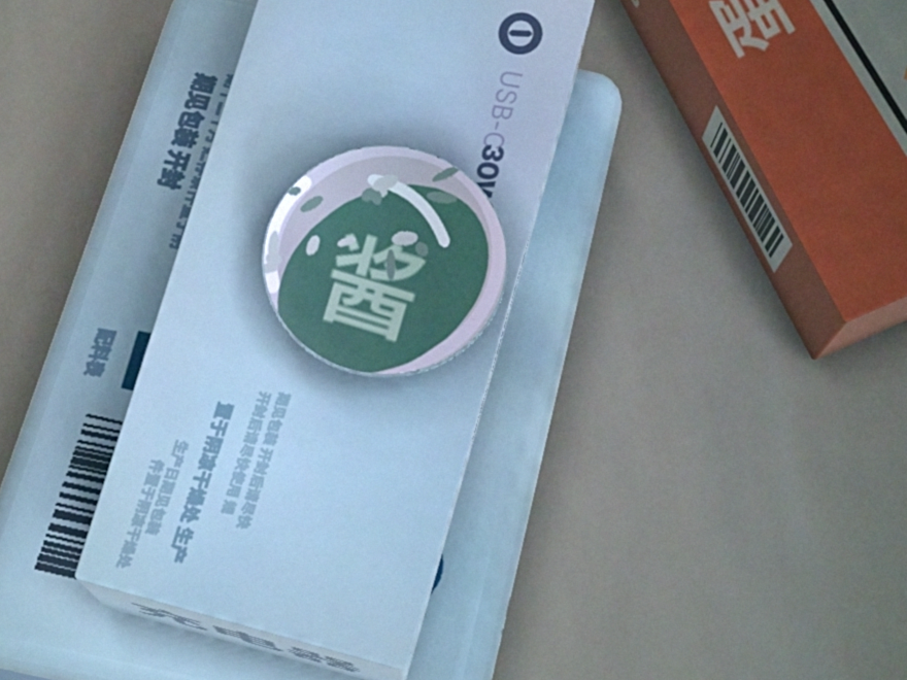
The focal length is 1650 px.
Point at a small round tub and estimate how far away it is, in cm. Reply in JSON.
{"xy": [355, 227], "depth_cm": 28.3}
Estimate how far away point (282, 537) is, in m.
0.283
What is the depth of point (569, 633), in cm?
35.3
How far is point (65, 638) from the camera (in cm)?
31.0
